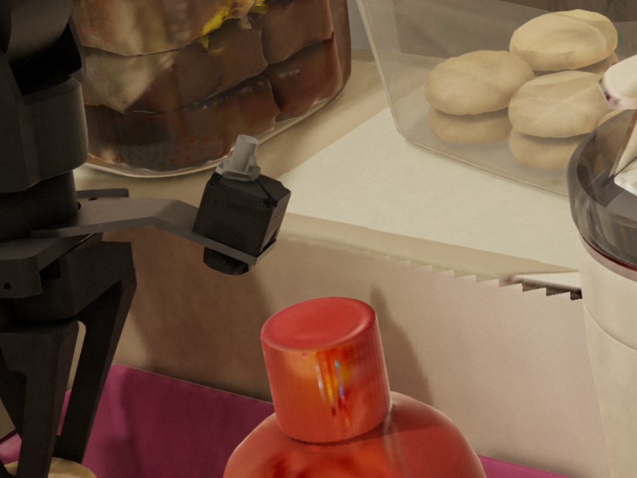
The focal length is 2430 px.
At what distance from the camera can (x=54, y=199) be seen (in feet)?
2.763

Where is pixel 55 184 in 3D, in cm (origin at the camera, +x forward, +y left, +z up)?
(84.2, 9.1, 1.9)

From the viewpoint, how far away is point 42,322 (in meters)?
0.836

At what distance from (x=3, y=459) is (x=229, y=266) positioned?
173 mm

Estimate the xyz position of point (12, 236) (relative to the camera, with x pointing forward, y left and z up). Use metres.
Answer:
(0.834, 0.105, 0.001)

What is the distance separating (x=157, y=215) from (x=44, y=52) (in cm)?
7.9

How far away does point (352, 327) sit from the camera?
647 mm

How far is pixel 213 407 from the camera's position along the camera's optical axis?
96.6 cm

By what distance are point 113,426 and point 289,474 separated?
0.349 m

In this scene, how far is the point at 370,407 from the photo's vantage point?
650 mm

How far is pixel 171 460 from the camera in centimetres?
97.6

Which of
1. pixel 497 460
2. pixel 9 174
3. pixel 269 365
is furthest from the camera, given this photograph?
pixel 497 460

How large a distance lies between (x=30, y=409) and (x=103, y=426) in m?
0.150

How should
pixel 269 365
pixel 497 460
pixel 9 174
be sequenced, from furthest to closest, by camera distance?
pixel 497 460, pixel 9 174, pixel 269 365

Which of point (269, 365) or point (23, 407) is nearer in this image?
point (269, 365)

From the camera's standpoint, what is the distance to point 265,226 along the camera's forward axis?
82.2cm

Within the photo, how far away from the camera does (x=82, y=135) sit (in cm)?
84.6

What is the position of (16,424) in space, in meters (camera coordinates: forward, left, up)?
(0.901, 0.112, -0.069)

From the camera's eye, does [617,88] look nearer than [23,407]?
Yes

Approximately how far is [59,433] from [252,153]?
198 mm

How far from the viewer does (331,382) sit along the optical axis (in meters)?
0.642

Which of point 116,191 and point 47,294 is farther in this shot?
point 116,191

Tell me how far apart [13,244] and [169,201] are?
0.059 metres
